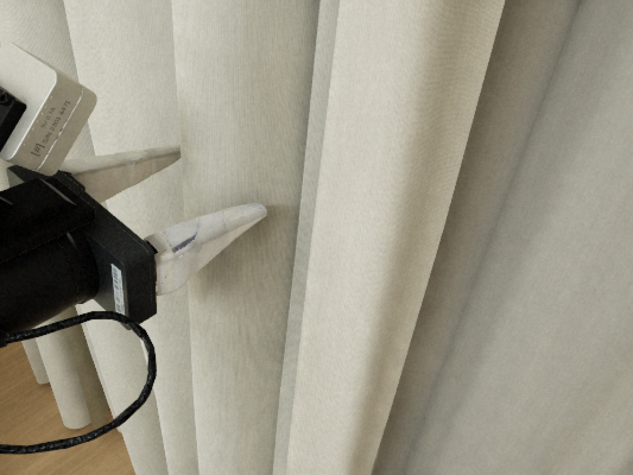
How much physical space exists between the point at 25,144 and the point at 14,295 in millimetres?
72

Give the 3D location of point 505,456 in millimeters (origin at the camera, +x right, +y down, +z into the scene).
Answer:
(185, 215, 600)

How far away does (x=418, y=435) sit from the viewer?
2.411ft

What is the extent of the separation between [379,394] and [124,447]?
44.97 inches

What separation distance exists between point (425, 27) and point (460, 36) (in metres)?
0.032

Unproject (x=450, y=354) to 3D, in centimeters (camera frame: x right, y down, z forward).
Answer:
(13.5, 11.8, 61.5)

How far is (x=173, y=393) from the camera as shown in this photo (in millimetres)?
790

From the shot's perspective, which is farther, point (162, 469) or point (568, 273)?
point (162, 469)

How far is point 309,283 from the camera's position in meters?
0.408

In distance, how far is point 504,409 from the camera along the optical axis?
558 mm

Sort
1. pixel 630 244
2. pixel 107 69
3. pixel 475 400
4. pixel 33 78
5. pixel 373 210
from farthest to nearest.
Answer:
pixel 475 400
pixel 107 69
pixel 630 244
pixel 373 210
pixel 33 78

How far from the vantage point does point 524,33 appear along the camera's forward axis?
0.369 m

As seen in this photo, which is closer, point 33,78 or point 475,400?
point 33,78

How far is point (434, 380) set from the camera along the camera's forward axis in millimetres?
652

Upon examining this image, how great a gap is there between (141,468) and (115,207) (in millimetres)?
751

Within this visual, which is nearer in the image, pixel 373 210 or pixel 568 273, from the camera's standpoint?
pixel 373 210

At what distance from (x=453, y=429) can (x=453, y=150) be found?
0.367m

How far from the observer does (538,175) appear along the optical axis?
431mm

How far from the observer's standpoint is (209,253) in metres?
0.330

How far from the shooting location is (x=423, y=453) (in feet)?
2.369

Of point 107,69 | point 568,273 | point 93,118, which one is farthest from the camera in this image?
point 93,118

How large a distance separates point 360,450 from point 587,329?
0.234 m

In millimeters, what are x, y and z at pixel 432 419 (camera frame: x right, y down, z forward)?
(130, 203, 682)
